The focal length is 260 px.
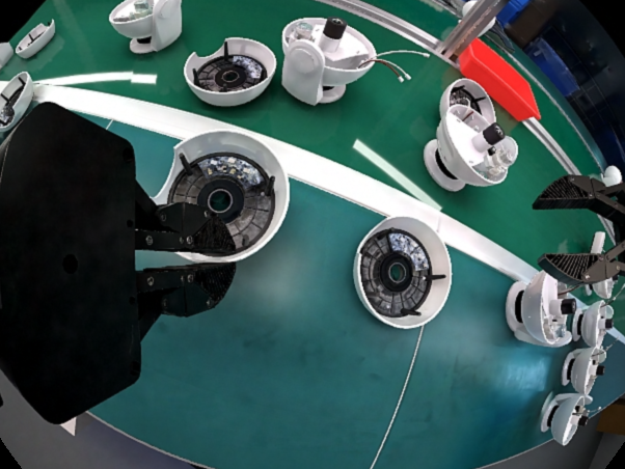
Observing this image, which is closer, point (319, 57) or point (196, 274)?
point (196, 274)

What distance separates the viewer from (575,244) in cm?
44.2

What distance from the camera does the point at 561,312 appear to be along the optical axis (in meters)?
0.235

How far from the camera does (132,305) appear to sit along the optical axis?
0.215 ft

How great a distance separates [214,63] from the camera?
29.1 centimetres

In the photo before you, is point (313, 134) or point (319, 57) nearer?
point (319, 57)

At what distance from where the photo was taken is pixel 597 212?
0.473 feet

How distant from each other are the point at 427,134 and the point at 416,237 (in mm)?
183

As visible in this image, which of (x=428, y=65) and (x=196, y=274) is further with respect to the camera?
(x=428, y=65)

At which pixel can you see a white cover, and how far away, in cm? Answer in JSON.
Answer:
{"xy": [232, 63], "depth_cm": 29.7}

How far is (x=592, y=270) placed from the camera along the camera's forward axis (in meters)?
0.125

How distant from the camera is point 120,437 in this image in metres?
0.644

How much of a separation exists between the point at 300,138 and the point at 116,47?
398 mm

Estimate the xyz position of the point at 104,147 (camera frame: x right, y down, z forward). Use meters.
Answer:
(-0.061, -0.026, 0.055)

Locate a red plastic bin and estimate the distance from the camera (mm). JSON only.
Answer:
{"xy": [516, 95], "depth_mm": 399}

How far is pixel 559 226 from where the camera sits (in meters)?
0.423

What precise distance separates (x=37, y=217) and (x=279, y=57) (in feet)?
1.300

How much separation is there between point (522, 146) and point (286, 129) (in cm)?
55.9

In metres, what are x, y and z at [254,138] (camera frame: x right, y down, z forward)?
(-0.050, -0.084, 0.210)
